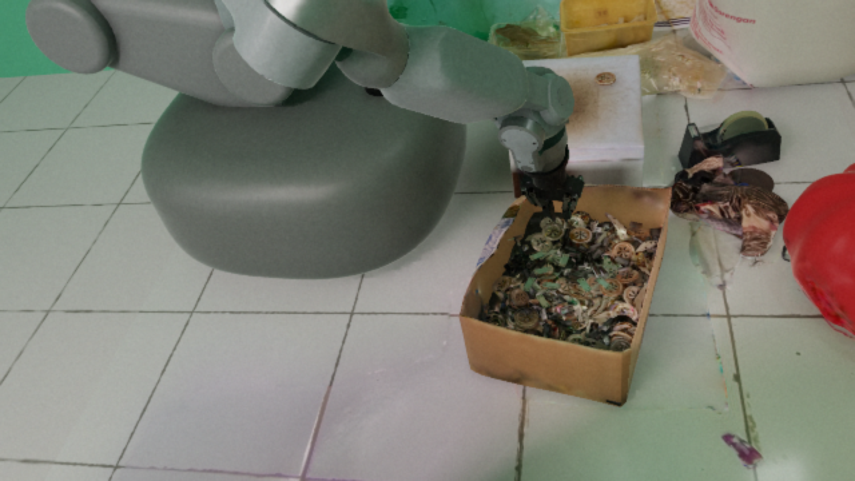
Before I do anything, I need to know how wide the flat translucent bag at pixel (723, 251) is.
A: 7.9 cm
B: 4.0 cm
A: 7.9 cm
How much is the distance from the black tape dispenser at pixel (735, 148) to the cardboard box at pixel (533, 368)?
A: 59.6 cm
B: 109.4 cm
A: 59.6 cm
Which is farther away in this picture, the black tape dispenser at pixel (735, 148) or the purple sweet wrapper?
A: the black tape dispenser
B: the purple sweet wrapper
A: the black tape dispenser
